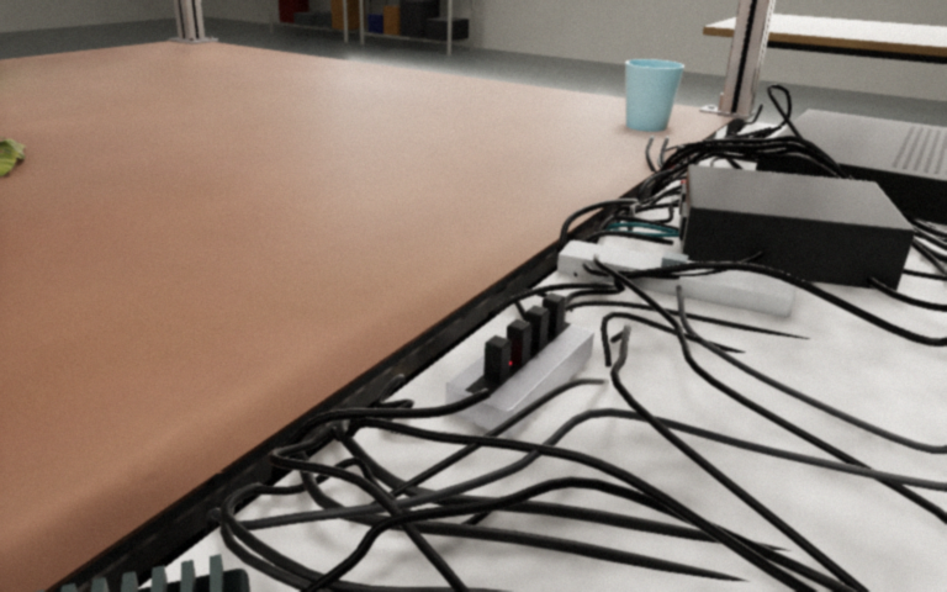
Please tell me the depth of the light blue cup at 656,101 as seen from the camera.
About 95.1 cm.

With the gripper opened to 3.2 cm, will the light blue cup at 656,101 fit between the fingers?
No.

